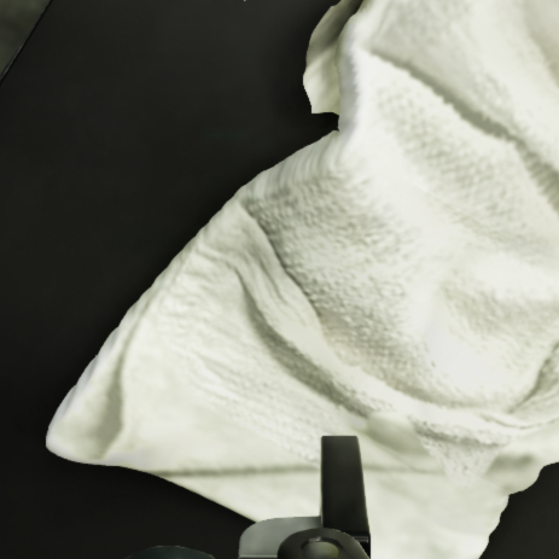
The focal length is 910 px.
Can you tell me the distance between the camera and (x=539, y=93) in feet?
1.062

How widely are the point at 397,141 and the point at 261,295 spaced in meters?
0.082

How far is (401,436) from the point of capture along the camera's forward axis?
36.9 cm

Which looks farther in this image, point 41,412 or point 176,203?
point 41,412

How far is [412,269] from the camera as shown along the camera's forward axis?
33.9 centimetres

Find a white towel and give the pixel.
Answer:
(548, 167)

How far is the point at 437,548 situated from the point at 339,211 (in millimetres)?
175

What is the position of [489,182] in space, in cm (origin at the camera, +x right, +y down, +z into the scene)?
(7.6, -3.5, 32.9)

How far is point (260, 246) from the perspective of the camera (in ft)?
1.160

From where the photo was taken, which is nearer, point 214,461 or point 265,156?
point 265,156

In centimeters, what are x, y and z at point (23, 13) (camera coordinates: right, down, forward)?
(-29.6, -30.7, 105.3)

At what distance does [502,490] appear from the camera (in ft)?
1.238

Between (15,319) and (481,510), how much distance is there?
0.215 metres

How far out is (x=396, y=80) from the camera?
0.318m

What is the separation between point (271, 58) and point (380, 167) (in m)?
0.074

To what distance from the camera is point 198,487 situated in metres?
0.401

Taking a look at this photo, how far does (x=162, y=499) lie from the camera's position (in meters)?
0.414

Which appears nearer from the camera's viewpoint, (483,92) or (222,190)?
(483,92)
